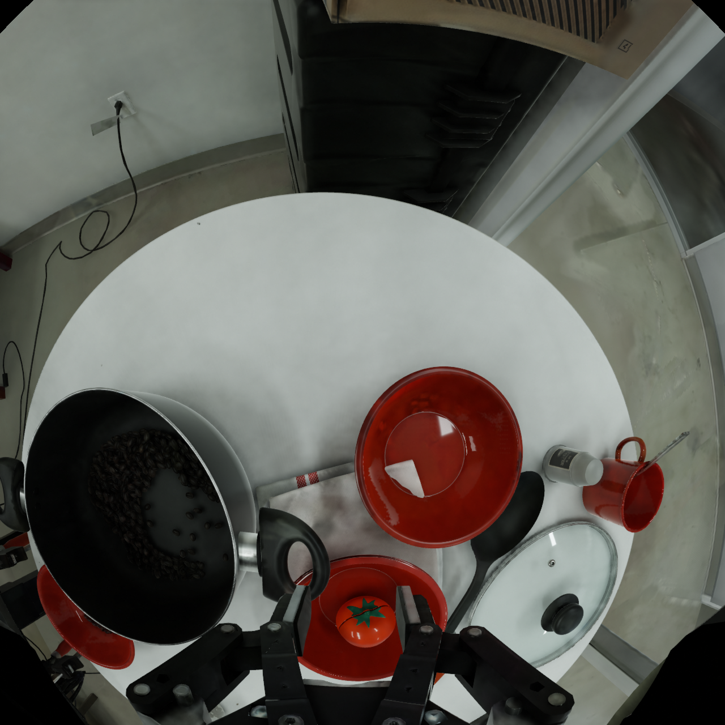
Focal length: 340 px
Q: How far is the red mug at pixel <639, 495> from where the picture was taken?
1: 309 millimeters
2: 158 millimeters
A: 1: 309 millimeters
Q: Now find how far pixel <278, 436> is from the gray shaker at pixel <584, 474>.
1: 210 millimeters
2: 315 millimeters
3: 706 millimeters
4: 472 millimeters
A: 2: 315 millimeters
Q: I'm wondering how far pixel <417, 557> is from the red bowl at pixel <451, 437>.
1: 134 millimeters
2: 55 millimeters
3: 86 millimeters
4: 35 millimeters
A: 1: 134 millimeters
